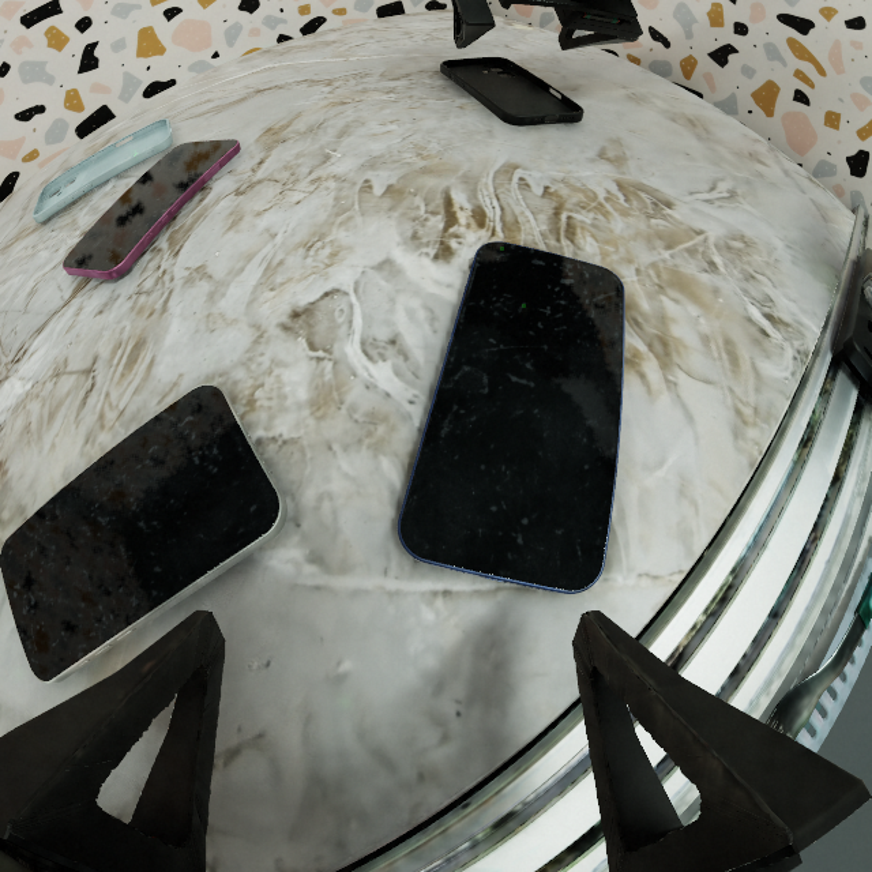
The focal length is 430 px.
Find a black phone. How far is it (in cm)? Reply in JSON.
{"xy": [551, 478], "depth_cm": 14.3}
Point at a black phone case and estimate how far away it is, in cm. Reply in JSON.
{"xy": [534, 104], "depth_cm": 27.3}
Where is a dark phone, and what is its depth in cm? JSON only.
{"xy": [179, 172], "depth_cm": 22.4}
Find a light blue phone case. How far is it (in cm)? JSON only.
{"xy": [151, 139], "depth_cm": 26.8}
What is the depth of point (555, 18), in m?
0.445
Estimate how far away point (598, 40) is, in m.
0.209
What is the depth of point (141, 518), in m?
0.133
